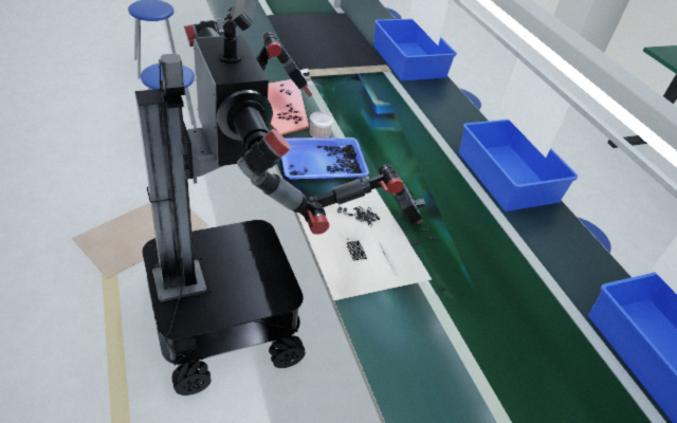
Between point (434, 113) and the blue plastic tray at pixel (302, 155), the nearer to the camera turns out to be the blue plastic tray at pixel (302, 155).
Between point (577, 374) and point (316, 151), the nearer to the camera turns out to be point (577, 374).
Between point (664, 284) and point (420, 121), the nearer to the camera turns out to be point (664, 284).
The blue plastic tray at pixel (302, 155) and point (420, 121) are 2.1 ft apart.
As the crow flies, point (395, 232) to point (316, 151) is 1.7 ft.
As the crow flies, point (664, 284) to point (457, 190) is 2.6 ft.
